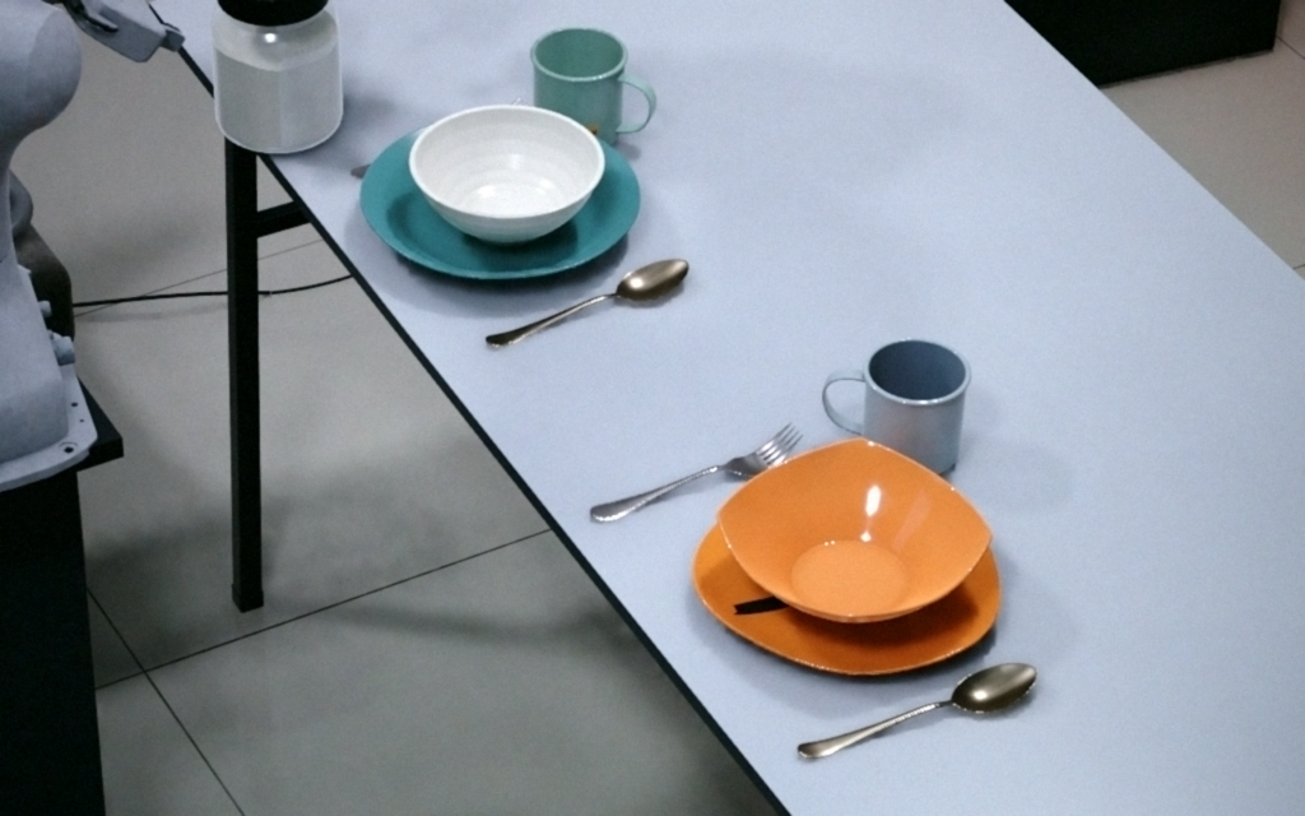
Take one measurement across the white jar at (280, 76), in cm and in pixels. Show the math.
True span ≈ 11.5 cm
Endpoints: (213, 79), (341, 74)
Span in the image = √((341 − 213)² + (79 − 74)²) = 128 px
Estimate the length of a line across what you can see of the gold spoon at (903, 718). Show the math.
True span ≈ 20.2 cm
Endpoints: (799, 753), (1037, 674)
Span in the image = √((1037 − 799)² + (753 − 674)²) = 251 px
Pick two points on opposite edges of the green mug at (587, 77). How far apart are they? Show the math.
True span ≈ 12.6 cm
Endpoints: (530, 49), (654, 111)
Span in the image = √((654 − 530)² + (111 − 49)²) = 139 px
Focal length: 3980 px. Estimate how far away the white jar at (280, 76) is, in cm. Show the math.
Depth = focal length × true span / span in the image = 3980 × 11.5 / 128 = 357.6 cm
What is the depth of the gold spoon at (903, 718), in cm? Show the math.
Depth = focal length × true span / span in the image = 3980 × 20.2 / 251 = 320.3 cm
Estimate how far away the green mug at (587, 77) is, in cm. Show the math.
Depth = focal length × true span / span in the image = 3980 × 12.6 / 139 = 360.8 cm
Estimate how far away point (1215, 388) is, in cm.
336.6
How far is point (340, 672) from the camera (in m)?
4.167
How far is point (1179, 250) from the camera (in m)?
3.517
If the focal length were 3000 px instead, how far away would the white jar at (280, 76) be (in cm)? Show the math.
Depth = focal length × true span / span in the image = 3000 × 11.5 / 128 = 269.5 cm
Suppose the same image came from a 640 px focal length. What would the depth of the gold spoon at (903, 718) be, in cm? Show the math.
Depth = focal length × true span / span in the image = 640 × 20.2 / 251 = 51.5 cm
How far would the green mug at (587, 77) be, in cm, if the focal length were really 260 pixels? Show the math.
Depth = focal length × true span / span in the image = 260 × 12.6 / 139 = 23.6 cm
